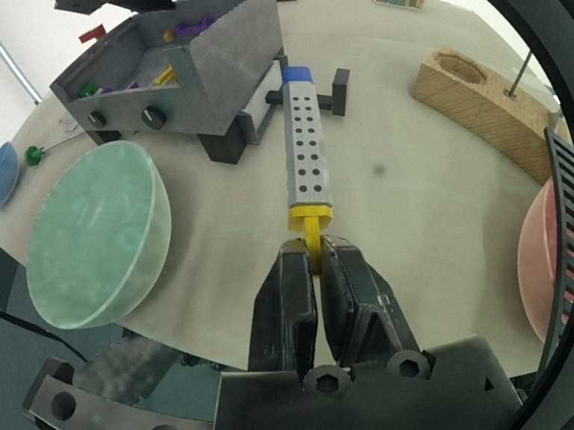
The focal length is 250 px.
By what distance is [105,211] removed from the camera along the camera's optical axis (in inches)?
6.89

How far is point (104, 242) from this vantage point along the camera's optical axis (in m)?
0.170

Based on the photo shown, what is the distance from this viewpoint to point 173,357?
1.336 ft

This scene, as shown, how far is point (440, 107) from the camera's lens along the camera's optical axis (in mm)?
193

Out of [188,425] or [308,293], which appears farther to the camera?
[308,293]

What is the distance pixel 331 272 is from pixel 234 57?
0.149 metres

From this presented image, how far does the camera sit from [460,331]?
0.387 feet

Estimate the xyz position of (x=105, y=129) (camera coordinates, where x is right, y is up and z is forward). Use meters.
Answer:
(-0.174, 0.082, 0.190)

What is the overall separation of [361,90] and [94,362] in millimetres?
503

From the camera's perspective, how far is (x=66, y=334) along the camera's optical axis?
0.868 metres

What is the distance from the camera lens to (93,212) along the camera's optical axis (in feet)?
0.559

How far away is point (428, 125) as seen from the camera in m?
0.193

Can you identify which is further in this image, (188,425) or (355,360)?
(355,360)

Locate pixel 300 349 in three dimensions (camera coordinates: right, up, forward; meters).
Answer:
(0.003, -0.033, 0.056)

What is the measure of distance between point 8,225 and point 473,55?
0.743 m

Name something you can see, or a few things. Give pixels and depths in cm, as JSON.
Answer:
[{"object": "green-knobbed metal rod", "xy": [36, 155], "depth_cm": 24.1}, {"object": "tool block", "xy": [470, 95], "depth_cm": 16.0}, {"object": "perforated grey tube", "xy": [309, 152], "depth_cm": 10.3}, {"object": "yellow plug", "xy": [299, 219], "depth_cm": 9.6}, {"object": "green bowl", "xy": [102, 269], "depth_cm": 15.9}, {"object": "barbecue", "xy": [226, 44], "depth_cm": 13.0}]

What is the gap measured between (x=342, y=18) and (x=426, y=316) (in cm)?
42.8

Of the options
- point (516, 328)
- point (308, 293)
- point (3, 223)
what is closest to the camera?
point (308, 293)
